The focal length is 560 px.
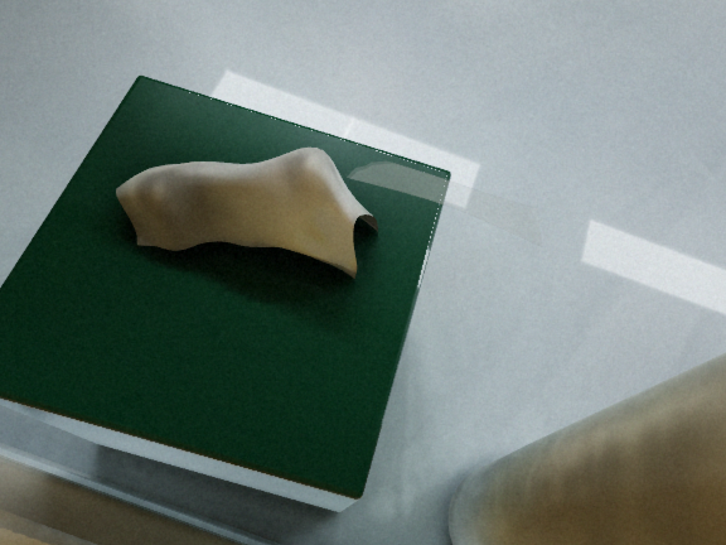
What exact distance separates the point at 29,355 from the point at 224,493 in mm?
127

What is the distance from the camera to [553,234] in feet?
1.077

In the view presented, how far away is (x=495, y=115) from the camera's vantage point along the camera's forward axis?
0.362 m

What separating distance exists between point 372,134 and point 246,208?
201 millimetres

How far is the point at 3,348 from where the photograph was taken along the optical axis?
0.519 ft

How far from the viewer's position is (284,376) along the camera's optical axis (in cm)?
16.1

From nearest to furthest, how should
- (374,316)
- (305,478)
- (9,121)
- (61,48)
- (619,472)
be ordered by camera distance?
(619,472), (305,478), (374,316), (9,121), (61,48)

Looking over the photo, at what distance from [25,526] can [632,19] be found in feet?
1.560

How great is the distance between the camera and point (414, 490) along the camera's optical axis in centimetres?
26.1

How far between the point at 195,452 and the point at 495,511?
0.101 m

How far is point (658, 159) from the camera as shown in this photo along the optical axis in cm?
36.0

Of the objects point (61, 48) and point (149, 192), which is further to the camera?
point (61, 48)

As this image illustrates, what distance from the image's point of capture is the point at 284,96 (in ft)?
1.155

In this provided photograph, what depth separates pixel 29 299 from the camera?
16.5cm

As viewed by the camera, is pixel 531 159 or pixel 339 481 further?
pixel 531 159

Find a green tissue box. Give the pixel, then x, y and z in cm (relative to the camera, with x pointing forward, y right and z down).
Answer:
[179,390], at (15.7, -5.0, 3.2)

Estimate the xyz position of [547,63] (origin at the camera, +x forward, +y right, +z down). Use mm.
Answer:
(387, 130, -147)

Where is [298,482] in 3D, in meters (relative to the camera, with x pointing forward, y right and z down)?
(0.151, -0.017, 0.056)
